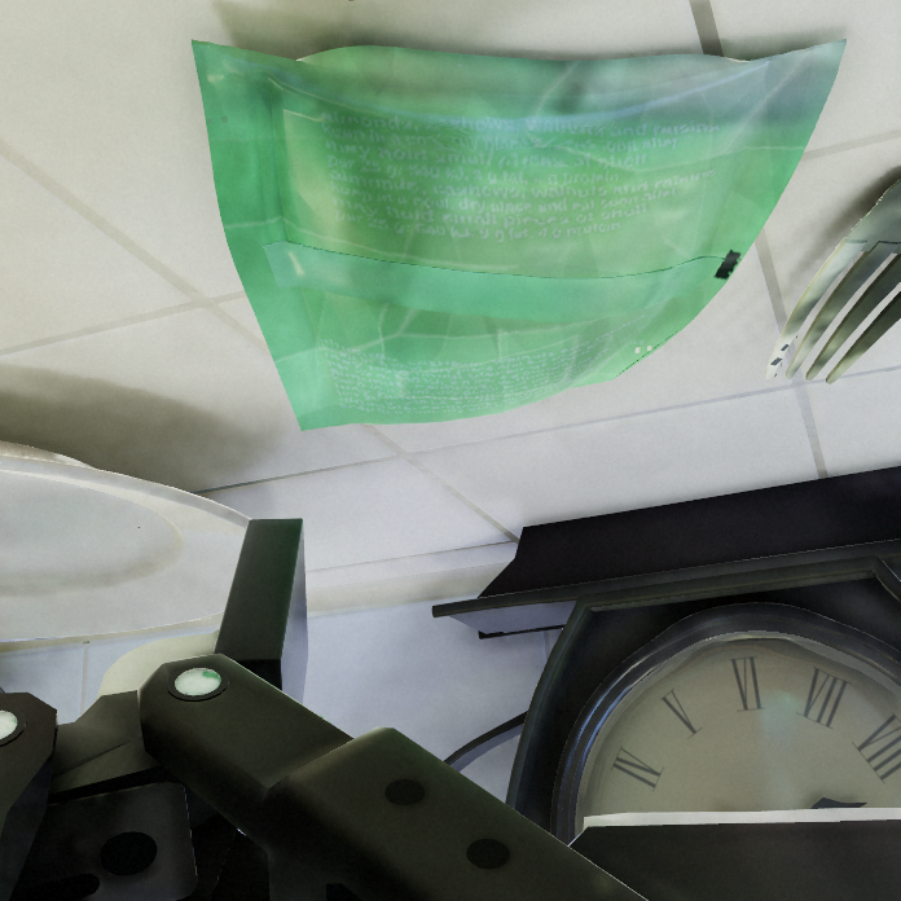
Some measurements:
- Tool tip up/down in camera frame to the green packet: Up.
- the fork at (883,222) sideways distance from gripper: 0.061 meters right.
- alignment offset from the gripper axis to the spot at (311,174): 0.042 meters left, 0.050 meters up.
- sideways alignment to the green packet: 0.013 meters left.
- the spot at (889,499) lateral position vs fingertips: 0.130 meters right.
- axial distance tip to the spot at (889,499): 0.177 meters.
- jaw tips to the green packet forward along the gripper's axis: 0.025 meters.
